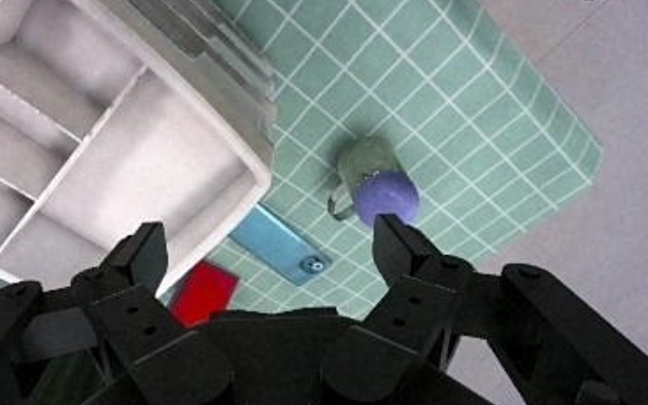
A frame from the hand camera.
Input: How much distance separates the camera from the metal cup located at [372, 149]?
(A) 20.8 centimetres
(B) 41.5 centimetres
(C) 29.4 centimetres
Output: B
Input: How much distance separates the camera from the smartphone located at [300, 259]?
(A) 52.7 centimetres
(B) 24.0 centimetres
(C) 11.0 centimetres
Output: A
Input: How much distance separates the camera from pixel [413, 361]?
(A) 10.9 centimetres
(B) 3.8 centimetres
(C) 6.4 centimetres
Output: C
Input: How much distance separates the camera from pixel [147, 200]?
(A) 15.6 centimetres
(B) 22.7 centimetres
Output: B
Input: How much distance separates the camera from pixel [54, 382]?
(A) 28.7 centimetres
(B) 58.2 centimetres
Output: B
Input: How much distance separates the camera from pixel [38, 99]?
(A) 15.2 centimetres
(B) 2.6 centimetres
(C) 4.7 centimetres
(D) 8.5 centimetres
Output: A
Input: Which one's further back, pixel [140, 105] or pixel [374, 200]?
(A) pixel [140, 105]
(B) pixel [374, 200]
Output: B
